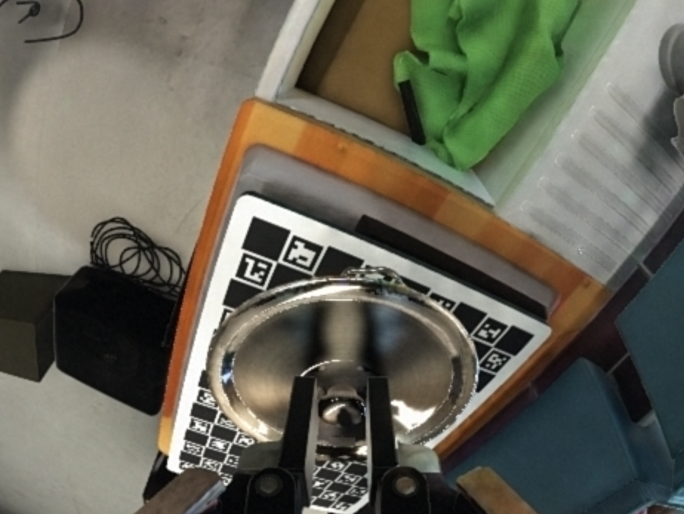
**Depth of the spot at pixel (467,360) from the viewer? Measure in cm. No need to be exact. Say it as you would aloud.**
Thirteen centimetres.

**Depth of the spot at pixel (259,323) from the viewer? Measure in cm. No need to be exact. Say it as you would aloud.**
Thirteen centimetres.

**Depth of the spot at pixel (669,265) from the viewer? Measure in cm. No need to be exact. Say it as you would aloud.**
Eighteen centimetres.

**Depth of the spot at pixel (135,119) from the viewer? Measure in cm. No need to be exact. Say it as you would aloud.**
Seventy-seven centimetres.

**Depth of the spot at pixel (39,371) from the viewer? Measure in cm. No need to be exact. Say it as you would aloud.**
Ninety centimetres.

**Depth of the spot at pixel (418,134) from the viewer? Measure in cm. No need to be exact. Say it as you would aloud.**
Twenty-nine centimetres.

